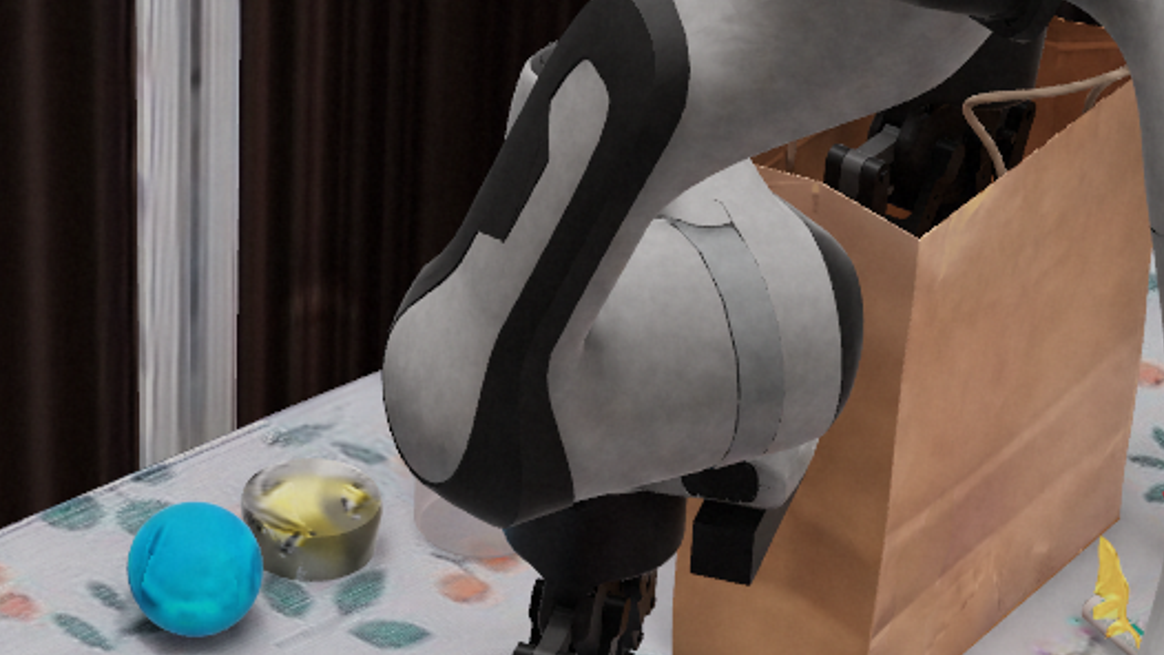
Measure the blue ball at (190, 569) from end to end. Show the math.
True size ≈ 5.9 cm
Edge pixels: (126, 569), (263, 569)
Size in the image = 263 - 126 = 137 px
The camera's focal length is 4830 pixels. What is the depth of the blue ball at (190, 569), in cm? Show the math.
Distance = focal length · true size / size in the image = 4830 · 5.9 / 137 = 208.0 cm
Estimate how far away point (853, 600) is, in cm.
204.9
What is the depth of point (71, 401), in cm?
240.1
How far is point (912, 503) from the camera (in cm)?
202.5
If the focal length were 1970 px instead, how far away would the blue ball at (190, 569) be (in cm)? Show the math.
Distance = focal length · true size / size in the image = 1970 · 5.9 / 137 = 84.8 cm
